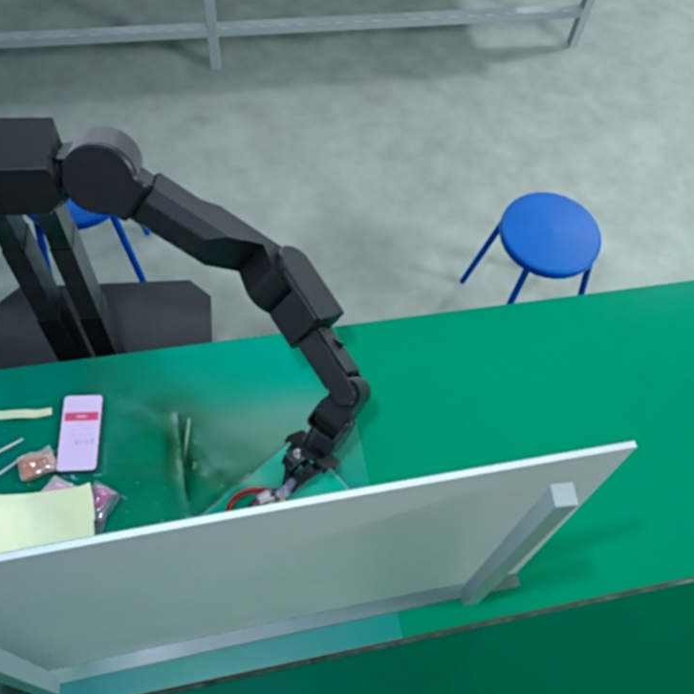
**Question:** How far away does the surface at 177,587 sit from the point where this was shot?
**Answer:** 1.08 meters

**Question:** How far away does the surface at 559,385 sit from the point where this was shot?
**Answer:** 1.70 meters

**Question:** How far away does the smartphone at 84,436 sit from the point where this was shot?
**Answer:** 1.57 meters

**Question:** How far away does the surface at 648,253 sit from the point where this was shot?
**Answer:** 2.86 meters

**Question:** How far away does the surface at 602,298 sit from the point where this was shot?
**Answer:** 1.83 meters

**Question:** How far away does the surface at 353,399 sit from the point where this was shot?
**Answer:** 1.42 meters

**Question:** Distance, the surface at 353,399 to the smartphone at 84,436?
**Answer:** 0.56 meters

**Question:** How far back from the lens is the surface at 140,379?
**Answer:** 1.65 meters

